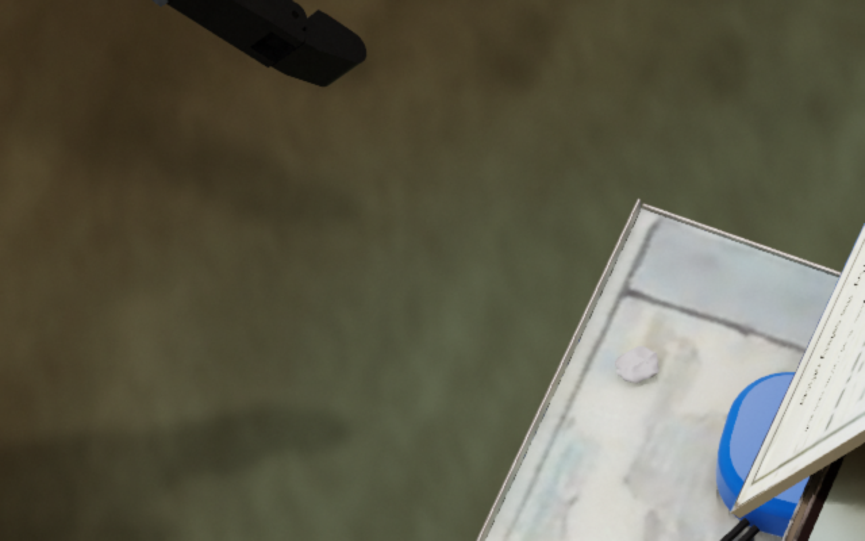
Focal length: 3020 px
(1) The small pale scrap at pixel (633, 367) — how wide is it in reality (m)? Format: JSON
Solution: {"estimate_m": 0.02}
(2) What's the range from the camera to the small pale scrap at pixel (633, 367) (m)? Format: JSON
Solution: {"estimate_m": 1.41}
